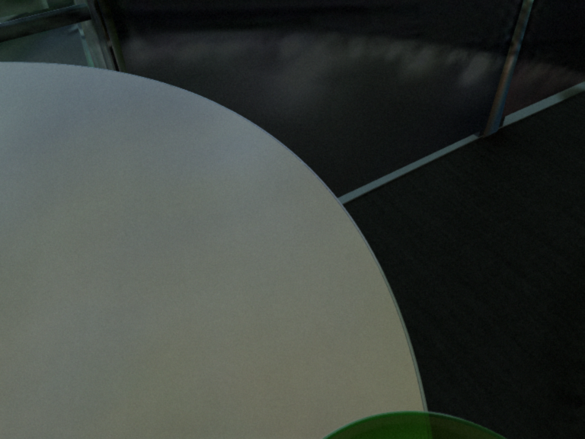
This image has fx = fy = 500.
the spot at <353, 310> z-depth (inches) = 15.0
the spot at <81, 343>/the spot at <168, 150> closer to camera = spot at <81, 343>
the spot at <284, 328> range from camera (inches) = 14.6
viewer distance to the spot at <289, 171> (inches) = 19.4
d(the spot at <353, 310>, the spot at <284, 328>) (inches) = 2.1
